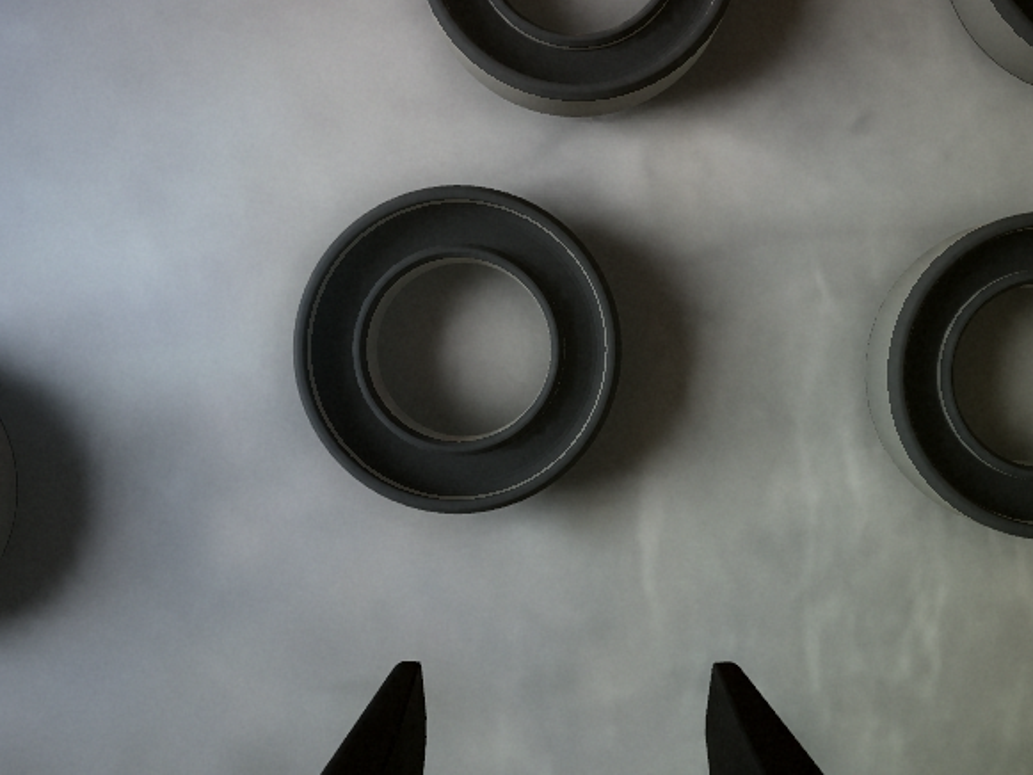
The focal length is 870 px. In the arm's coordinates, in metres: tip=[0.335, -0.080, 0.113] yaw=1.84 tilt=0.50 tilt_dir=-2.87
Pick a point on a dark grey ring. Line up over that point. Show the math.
Dark grey ring: pixel (905, 347)
Where the gripper would land: (558, 546)
Gap right in the image ~ 0.078 m
Gap up in the image ~ 0.048 m
Image right, in the arm's axes = (cos(yaw), sin(yaw)) = (cos(1.84), sin(1.84)) = (-0.266, 0.964)
Image up, in the arm's axes = (-sin(yaw), cos(yaw)) = (-0.964, -0.266)
Move = gap right * image right + gap up * image up = 0.078 * (-0.266, 0.964) + 0.048 * (-0.964, -0.266) = (-0.067, 0.062) m
Target = tip + move = (0.335, -0.080) + (-0.067, 0.062) = (0.268, -0.018) m
Length of the move = sqrt((-0.067)**2 + 0.062**2) = 0.091 m
Lined up to begin with (within 0.02 m)? 0.091 >= 0.02, so no
